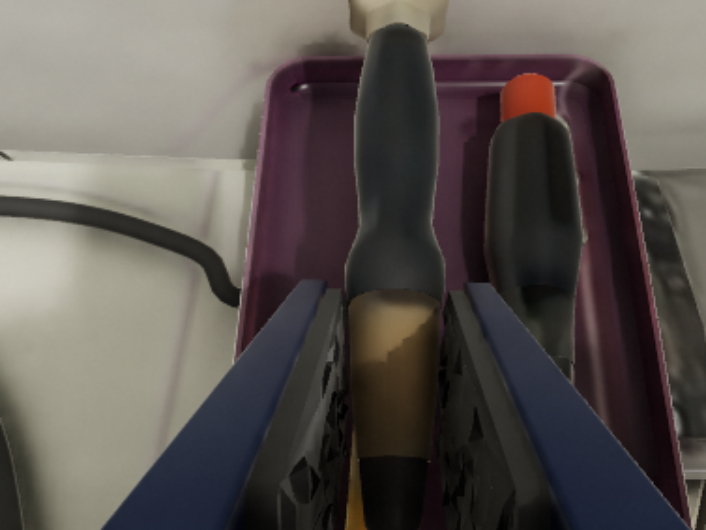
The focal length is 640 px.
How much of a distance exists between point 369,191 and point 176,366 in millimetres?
69

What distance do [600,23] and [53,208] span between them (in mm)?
127

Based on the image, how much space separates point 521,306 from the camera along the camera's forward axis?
0.344 feet

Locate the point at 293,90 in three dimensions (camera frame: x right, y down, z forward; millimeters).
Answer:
(-13, -38, 148)

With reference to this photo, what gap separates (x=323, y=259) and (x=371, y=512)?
0.211 feet

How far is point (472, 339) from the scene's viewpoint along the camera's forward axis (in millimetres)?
64

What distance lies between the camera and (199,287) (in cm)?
14.3

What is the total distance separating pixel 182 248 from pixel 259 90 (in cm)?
4.8

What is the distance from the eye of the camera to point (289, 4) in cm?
14.4

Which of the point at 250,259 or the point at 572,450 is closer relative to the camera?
the point at 572,450

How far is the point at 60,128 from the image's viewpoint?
0.611 feet

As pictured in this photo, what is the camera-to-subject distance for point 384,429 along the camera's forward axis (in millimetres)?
72

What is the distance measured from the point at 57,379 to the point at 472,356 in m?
0.106

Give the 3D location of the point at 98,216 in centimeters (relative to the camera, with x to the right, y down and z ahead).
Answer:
(-5.7, -1.0, 14.8)

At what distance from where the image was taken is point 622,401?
0.356 ft

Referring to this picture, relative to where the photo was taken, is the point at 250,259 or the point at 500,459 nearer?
the point at 500,459

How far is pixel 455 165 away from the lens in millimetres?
137

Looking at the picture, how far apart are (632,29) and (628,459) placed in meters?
0.129

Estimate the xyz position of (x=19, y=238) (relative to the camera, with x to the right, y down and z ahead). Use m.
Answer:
(-0.076, -0.005, 0.151)

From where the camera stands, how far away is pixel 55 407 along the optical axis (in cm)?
13.1
